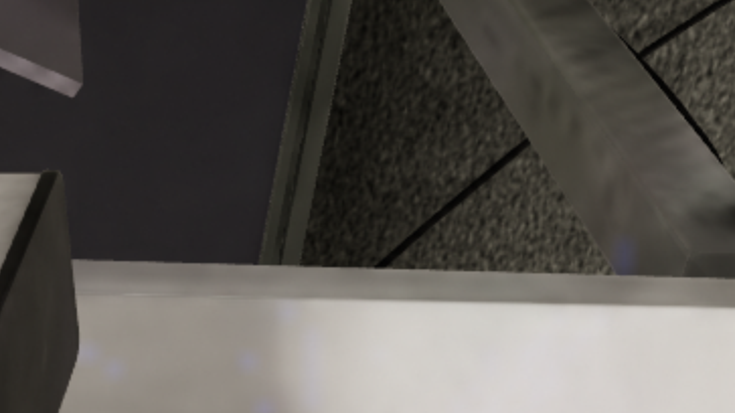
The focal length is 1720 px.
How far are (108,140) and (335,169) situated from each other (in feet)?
1.132

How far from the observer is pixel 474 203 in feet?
4.815

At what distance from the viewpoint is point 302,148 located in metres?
1.223

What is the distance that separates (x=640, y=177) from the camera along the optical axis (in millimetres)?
669

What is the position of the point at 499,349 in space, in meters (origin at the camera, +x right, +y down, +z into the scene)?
(0.044, 0.047, 0.572)

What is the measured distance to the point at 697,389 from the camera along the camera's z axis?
603 millimetres

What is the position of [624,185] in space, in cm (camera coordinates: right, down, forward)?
(10.2, -0.8, 67.9)

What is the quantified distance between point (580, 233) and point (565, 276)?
0.939m

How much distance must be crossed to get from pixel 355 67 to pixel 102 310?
85.5 cm

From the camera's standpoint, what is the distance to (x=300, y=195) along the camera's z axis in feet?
4.076

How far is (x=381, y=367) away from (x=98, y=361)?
92mm

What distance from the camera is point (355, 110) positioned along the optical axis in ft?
4.557

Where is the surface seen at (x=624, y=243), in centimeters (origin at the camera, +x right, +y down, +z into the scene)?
(10.2, 1.5, 67.8)

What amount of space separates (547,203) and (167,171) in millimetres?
465

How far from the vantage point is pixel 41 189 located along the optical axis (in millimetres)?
161

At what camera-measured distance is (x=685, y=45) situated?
143.4cm

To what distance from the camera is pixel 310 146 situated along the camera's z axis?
1.223 metres
